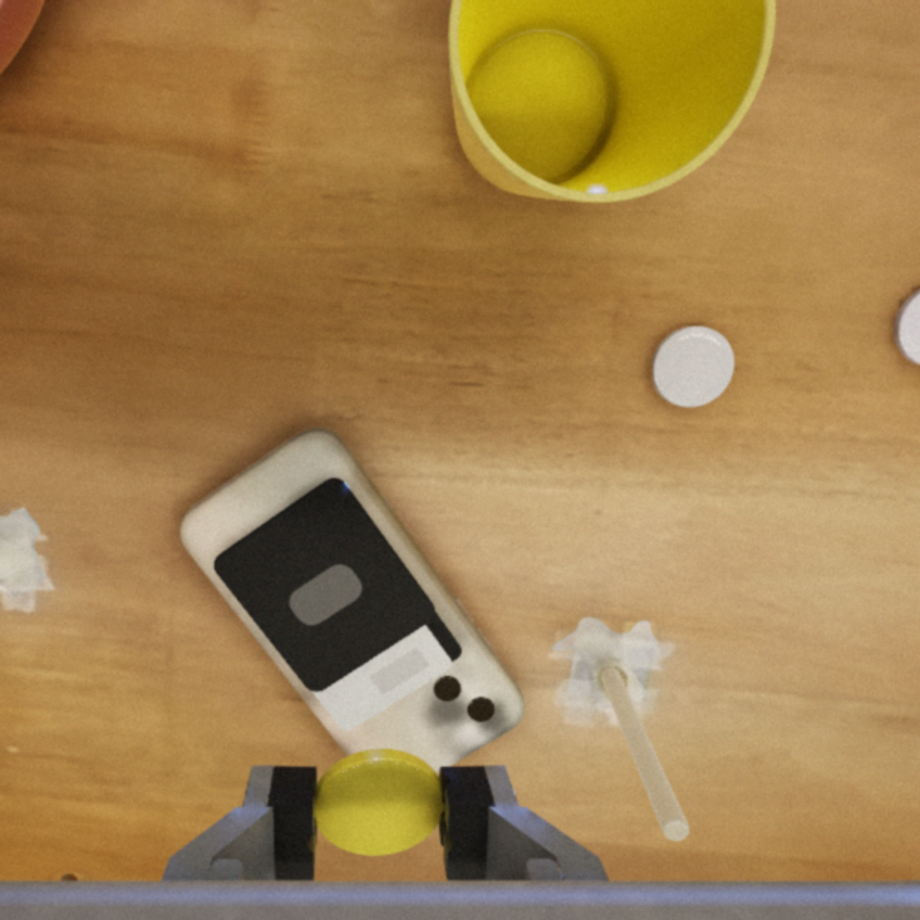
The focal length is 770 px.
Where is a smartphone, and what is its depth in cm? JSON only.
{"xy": [338, 564], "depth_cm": 28.7}
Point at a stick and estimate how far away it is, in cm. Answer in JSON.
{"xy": [658, 786], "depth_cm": 23.2}
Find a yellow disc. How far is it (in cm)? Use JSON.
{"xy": [386, 818], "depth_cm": 17.3}
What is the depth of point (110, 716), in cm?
32.0
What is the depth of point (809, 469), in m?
0.292
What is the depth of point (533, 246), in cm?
27.5
